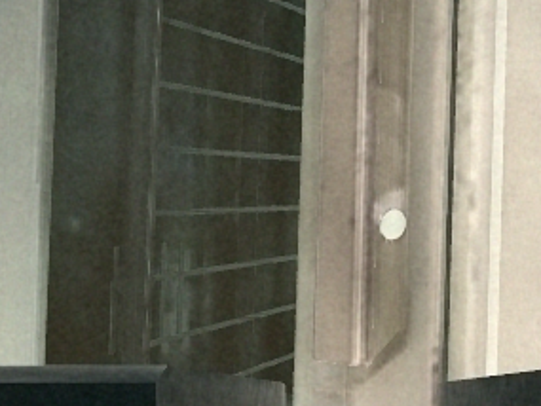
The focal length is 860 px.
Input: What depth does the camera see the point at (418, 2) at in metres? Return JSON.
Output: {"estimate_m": 0.202}
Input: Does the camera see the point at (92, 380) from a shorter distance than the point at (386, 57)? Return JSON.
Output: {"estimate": true}
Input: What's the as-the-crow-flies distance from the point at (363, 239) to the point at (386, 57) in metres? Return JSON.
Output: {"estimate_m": 0.040}
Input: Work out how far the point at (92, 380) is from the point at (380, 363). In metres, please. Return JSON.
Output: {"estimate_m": 0.123}
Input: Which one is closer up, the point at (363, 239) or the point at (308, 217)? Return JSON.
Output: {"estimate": "point at (363, 239)"}
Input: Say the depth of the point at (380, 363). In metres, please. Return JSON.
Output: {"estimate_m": 0.208}
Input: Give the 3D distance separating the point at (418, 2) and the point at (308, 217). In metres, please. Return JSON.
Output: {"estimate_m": 0.060}
